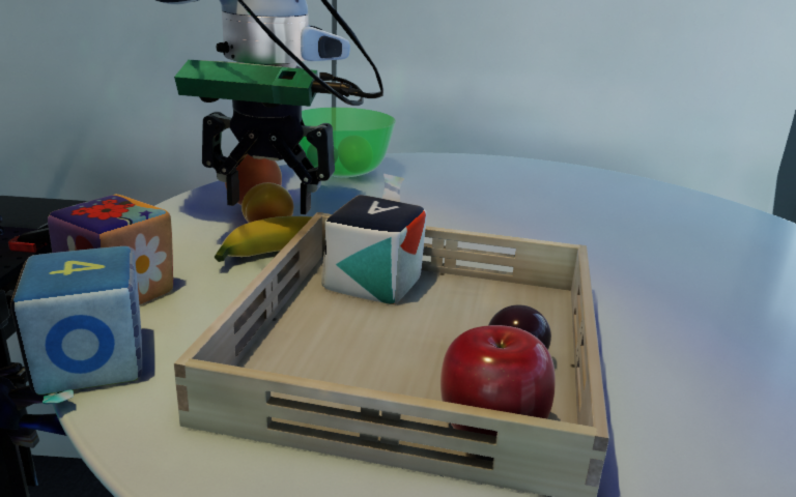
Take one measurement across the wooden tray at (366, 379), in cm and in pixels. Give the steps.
Physical span ≈ 27.9 cm
Edge pixels: (226, 306), (602, 377)
Span in pixels = √((602 − 226)² + (377 − 306)²) = 383 px
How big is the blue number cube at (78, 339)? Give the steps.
Physical span ≈ 10.5 cm
Edge pixels: (69, 250), (83, 388)
Span in pixels = √((83 − 69)² + (388 − 250)²) = 139 px
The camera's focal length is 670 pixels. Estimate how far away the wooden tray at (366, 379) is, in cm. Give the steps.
Depth = focal length × physical span ÷ span in pixels = 670 × 27.9 ÷ 383 = 48.8 cm
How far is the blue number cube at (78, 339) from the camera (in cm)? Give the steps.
Depth = focal length × physical span ÷ span in pixels = 670 × 10.5 ÷ 139 = 50.6 cm
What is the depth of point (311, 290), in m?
0.646
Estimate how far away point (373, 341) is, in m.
0.567
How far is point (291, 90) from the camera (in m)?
0.621
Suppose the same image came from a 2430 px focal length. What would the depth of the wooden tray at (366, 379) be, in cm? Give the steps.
Depth = focal length × physical span ÷ span in pixels = 2430 × 27.9 ÷ 383 = 177.0 cm
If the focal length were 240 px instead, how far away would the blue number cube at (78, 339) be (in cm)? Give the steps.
Depth = focal length × physical span ÷ span in pixels = 240 × 10.5 ÷ 139 = 18.1 cm
